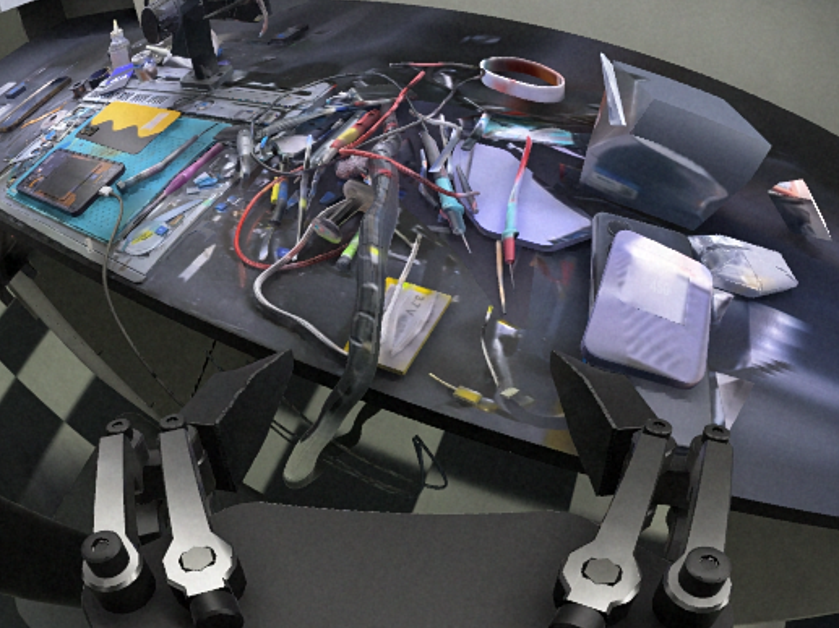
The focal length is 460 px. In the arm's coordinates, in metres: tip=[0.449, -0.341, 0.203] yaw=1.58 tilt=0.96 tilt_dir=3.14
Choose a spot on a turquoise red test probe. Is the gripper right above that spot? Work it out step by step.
Turquoise red test probe: at (512, 213)
Going straight down, the gripper lands at: (422, 477)
Offset right in the picture ≈ 0.063 m
Offset up in the picture ≈ 0.172 m
Picture right, in the arm's axes = (cos(yaw), sin(yaw)) = (cos(1.58), sin(1.58)) = (-0.009, 1.000)
Picture up, in the arm's axes = (-sin(yaw), cos(yaw)) = (-1.000, -0.009)
Move = offset right × picture right + offset up × picture up = 0.063 × (-0.009, 1.000) + 0.172 × (-1.000, -0.009) = (-0.173, 0.061) m
New position = tip + move = (0.449, -0.341) + (-0.173, 0.061) = (0.276, -0.280) m
Length of the move = √((-0.173)² + 0.061²) = 0.183 m
Lined up (within 0.02 m)? 0.183 ≥ 0.02, so no
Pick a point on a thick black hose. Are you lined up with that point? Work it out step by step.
Thick black hose: at (365, 315)
Going straight down, the gripper lands at: (422, 477)
Offset right in the picture ≈ -0.030 m
Offset up in the picture ≈ 0.059 m
Picture right, in the arm's axes = (cos(yaw), sin(yaw)) = (cos(1.58), sin(1.58)) = (-0.009, 1.000)
Picture up, in the arm's axes = (-sin(yaw), cos(yaw)) = (-1.000, -0.009)
Move = offset right × picture right + offset up × picture up = -0.030 × (-0.009, 1.000) + 0.059 × (-1.000, -0.009) = (-0.059, -0.031) m
New position = tip + move = (0.449, -0.341) + (-0.059, -0.031) = (0.390, -0.372) m
Length of the move = √((-0.059)² + (-0.031)²) = 0.067 m
Lined up (within 0.02 m)? 0.067 ≥ 0.02, so no
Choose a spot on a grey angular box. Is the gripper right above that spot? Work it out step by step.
Grey angular box: at (698, 146)
Going straight down, the gripper lands at: (422, 477)
Offset right in the picture ≈ 0.212 m
Offset up in the picture ≈ 0.201 m
Picture right, in the arm's axes = (cos(yaw), sin(yaw)) = (cos(1.58), sin(1.58)) = (-0.009, 1.000)
Picture up, in the arm's axes = (-sin(yaw), cos(yaw)) = (-1.000, -0.009)
Move = offset right × picture right + offset up × picture up = 0.212 × (-0.009, 1.000) + 0.201 × (-1.000, -0.009) = (-0.203, 0.210) m
New position = tip + move = (0.449, -0.341) + (-0.203, 0.210) = (0.246, -0.131) m
Length of the move = √((-0.203)² + 0.210²) = 0.292 m
Lined up (within 0.02 m)? 0.292 ≥ 0.02, so no
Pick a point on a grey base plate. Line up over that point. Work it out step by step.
Grey base plate: at (148, 263)
Going straight down, the gripper lands at: (422, 477)
Offset right in the picture ≈ -0.218 m
Offset up in the picture ≈ 0.128 m
Picture right, in the arm's axes = (cos(yaw), sin(yaw)) = (cos(1.58), sin(1.58)) = (-0.009, 1.000)
Picture up, in the arm's axes = (-sin(yaw), cos(yaw)) = (-1.000, -0.009)
Move = offset right × picture right + offset up × picture up = -0.218 × (-0.009, 1.000) + 0.128 × (-1.000, -0.009) = (-0.126, -0.219) m
New position = tip + move = (0.449, -0.341) + (-0.126, -0.219) = (0.323, -0.560) m
Length of the move = √((-0.126)² + (-0.219)²) = 0.253 m
Lined up to begin with (within 0.02 m)? 0.253 ≥ 0.02, so no
